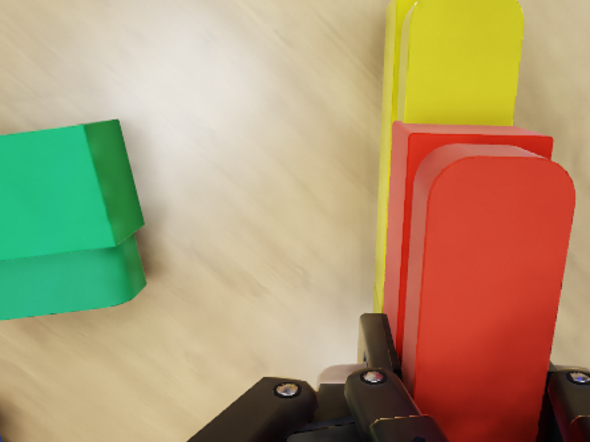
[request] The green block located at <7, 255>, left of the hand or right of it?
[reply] Left
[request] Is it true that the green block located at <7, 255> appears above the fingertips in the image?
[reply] Yes
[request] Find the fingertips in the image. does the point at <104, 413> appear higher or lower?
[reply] Lower
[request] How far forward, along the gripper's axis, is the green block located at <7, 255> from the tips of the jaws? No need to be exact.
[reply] ~3 cm
